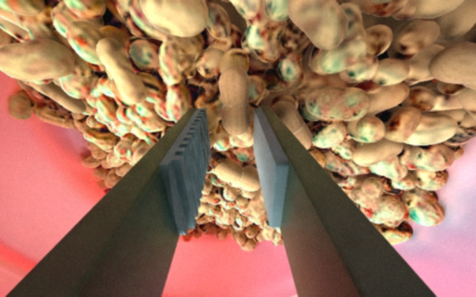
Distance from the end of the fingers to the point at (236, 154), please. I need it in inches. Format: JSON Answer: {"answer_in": 1.0}
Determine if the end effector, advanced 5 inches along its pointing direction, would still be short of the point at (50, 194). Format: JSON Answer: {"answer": false}
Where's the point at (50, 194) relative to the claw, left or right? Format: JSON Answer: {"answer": "left"}
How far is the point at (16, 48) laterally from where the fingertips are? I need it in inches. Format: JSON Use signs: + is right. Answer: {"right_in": -3.9}
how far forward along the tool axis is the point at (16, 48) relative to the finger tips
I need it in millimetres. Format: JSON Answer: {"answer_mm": 17}
